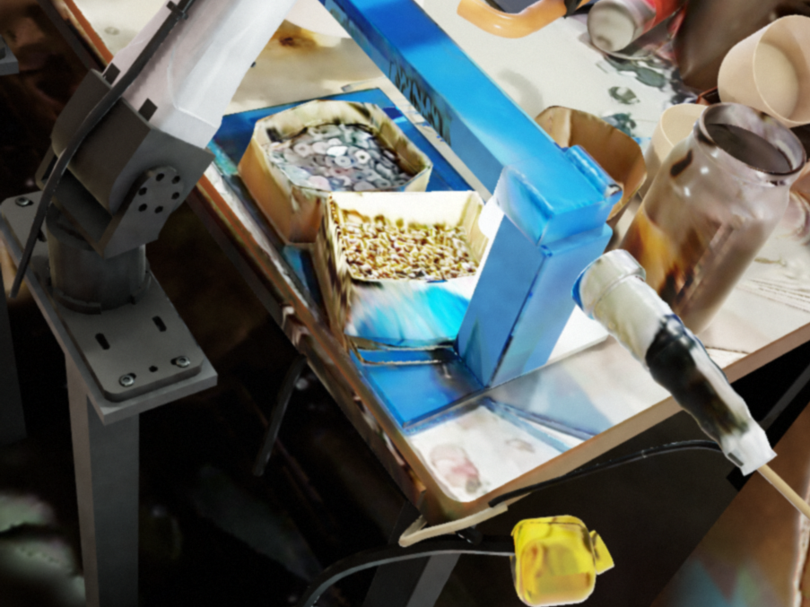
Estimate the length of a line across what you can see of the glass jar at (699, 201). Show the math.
Physical size ~ 9.9 cm
Opposite edges: (657, 173), (763, 245)
Size in pixels = sqrt((763 - 657)**2 + (245 - 173)**2) = 128 px
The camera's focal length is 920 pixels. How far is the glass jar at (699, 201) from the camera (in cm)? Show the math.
Distance = focal length * physical size / size in pixels = 920 * 9.9 / 128 = 71.2 cm
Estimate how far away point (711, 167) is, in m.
0.68
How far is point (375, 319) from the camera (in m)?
0.68
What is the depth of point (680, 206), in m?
0.70
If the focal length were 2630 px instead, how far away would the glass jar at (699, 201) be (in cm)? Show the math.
Distance = focal length * physical size / size in pixels = 2630 * 9.9 / 128 = 203.4 cm
